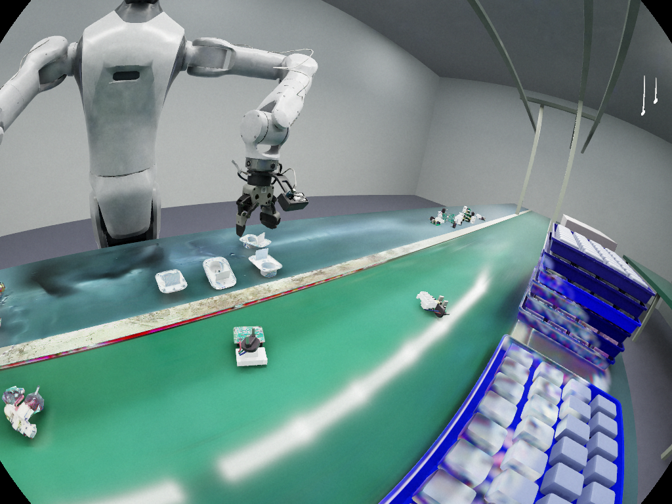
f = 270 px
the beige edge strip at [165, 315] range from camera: 40.0 cm
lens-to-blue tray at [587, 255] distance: 43.6 cm
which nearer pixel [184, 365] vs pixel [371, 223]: Pixel [184, 365]
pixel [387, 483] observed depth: 22.4 cm
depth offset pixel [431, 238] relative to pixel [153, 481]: 91.5 cm
